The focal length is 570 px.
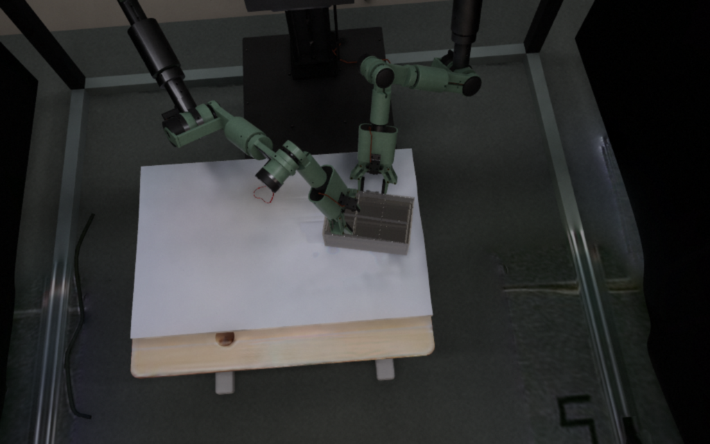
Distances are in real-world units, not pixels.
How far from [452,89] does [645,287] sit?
1.12 meters

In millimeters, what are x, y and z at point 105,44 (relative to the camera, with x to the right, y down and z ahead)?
(-1138, -809, 2609)

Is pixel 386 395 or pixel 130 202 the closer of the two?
pixel 386 395

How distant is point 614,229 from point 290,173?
1.59 metres

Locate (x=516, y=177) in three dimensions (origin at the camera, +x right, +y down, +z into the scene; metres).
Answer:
(0.663, -0.181, 2.348)

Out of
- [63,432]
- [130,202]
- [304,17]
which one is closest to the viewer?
[304,17]

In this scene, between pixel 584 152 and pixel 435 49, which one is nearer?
pixel 584 152

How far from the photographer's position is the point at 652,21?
188.1 centimetres

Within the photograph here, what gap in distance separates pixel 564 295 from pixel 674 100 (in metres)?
0.79

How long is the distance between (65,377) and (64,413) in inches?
4.90

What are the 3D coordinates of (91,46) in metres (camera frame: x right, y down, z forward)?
(-1.201, -0.802, 2.608)

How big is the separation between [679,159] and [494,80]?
0.89 meters

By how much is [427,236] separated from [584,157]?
0.75m

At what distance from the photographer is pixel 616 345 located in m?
2.11

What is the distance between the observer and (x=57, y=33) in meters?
2.63

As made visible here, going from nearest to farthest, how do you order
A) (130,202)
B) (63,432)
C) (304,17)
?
(304,17)
(63,432)
(130,202)

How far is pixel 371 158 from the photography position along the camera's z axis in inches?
58.64

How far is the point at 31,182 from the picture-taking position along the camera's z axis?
2375mm

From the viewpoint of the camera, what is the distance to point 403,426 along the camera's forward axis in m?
2.02

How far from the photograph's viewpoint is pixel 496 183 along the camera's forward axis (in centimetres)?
234.1

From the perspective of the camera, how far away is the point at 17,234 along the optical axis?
7.162 ft

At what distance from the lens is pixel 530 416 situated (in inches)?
79.86

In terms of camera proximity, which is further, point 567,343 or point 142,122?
point 142,122
